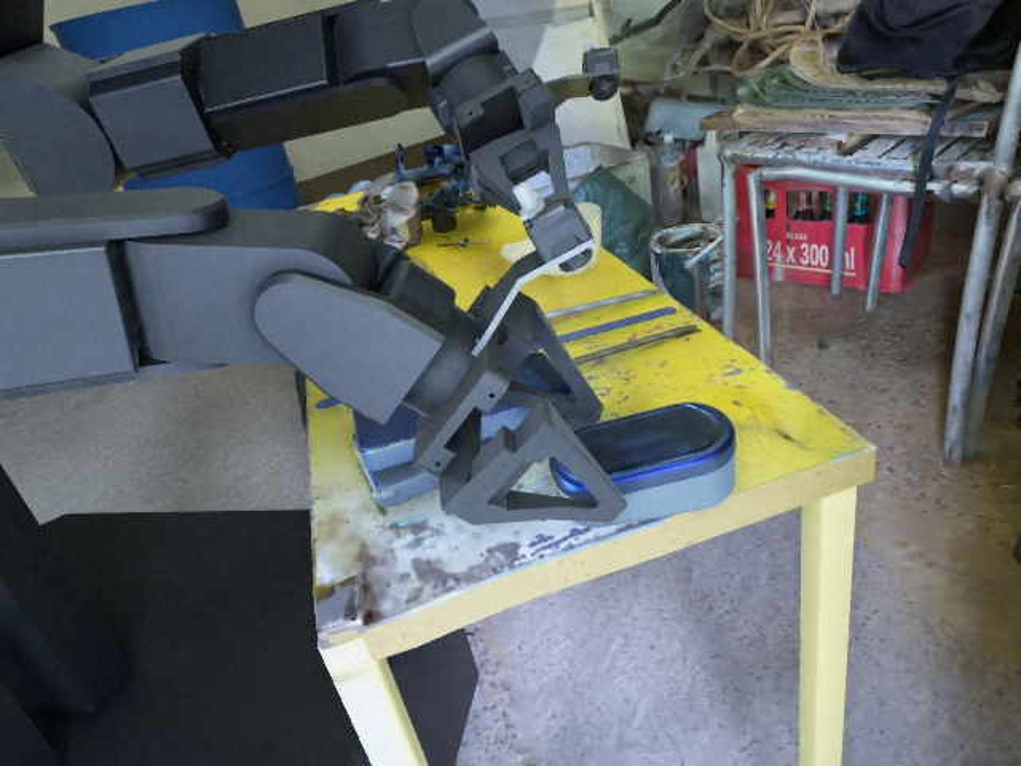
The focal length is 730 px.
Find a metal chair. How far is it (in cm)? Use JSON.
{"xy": [989, 152], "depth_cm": 93.5}
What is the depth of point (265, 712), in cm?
62.2
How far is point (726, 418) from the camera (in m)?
0.41
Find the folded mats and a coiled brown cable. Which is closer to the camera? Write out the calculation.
Folded mats: pixel (878, 102), depth ≈ 98.9 cm
Coiled brown cable: pixel (747, 32), depth ≈ 186.1 cm
Comparison: 98.9 < 186.1
Closer: folded mats
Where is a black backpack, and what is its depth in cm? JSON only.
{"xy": [918, 42], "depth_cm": 94.1}
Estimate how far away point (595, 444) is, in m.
0.42
